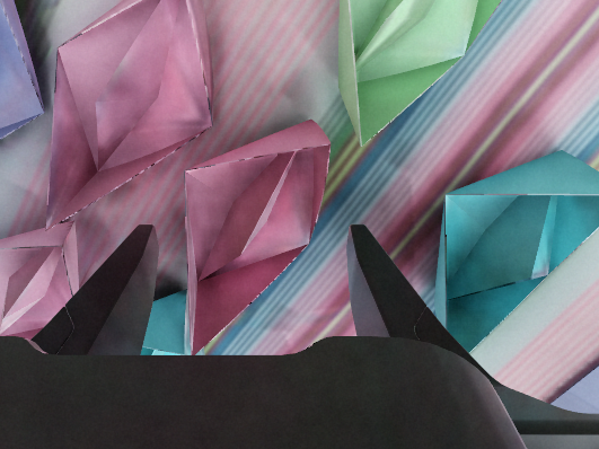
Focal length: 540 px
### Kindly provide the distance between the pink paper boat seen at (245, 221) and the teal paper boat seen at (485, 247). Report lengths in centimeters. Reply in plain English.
About 7.5 cm apart.

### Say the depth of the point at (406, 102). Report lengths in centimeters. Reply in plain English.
It's about 13.7 cm away.

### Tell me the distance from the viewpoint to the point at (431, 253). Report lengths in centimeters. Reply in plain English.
About 17.7 cm from the camera.

